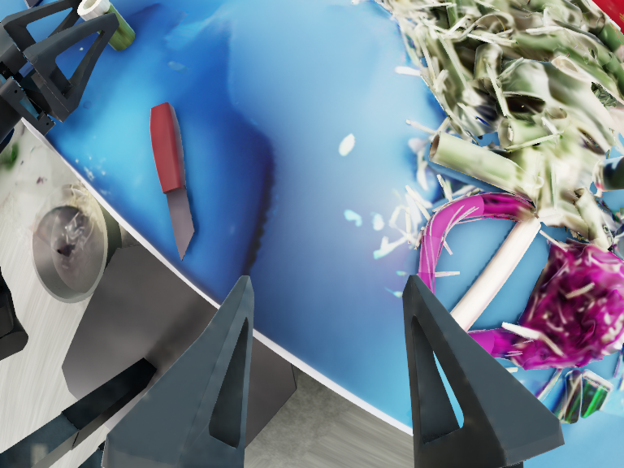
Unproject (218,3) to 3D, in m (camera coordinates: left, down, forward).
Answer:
(0.086, -0.212, 0.228)

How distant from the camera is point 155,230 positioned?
8.72 inches

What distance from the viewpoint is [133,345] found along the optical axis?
735mm

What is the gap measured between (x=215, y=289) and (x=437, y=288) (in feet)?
0.54

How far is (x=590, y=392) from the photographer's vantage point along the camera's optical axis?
0.22 metres

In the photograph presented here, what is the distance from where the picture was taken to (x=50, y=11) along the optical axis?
152 millimetres

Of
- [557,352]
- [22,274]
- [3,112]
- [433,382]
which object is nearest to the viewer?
[433,382]

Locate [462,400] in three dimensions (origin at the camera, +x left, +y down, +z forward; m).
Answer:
(-0.039, 0.043, 0.067)

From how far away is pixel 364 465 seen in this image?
95.4 centimetres

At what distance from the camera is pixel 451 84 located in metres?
0.21

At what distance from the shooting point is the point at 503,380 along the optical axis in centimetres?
6.4

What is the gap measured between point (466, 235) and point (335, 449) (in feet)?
3.52

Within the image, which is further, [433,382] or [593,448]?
[593,448]

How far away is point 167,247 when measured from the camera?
0.22 meters

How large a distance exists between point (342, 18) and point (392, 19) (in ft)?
0.15

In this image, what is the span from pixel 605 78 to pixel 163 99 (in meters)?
0.43

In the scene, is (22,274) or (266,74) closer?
(266,74)

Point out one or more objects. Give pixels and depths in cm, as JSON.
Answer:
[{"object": "curved purple band", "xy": [498, 207], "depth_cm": 20.4}, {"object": "pale stick", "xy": [518, 244], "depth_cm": 20.5}]
